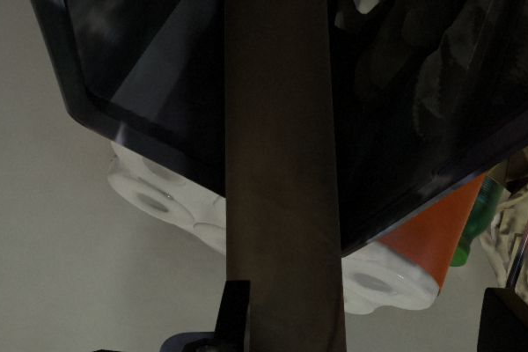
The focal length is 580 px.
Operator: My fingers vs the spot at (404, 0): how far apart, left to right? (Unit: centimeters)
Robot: 3.0 to the right
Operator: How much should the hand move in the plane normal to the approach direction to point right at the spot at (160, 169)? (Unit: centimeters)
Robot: 11.8 to the left; 2.9 down
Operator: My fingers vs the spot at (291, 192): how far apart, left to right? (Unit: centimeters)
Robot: 1.9 to the left
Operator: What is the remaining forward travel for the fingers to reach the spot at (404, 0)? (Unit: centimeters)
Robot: 10.8
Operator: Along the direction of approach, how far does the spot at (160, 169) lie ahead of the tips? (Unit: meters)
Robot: 0.317
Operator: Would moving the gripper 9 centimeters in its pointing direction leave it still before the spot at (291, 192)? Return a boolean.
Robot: False
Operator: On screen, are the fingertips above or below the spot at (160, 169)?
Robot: Below
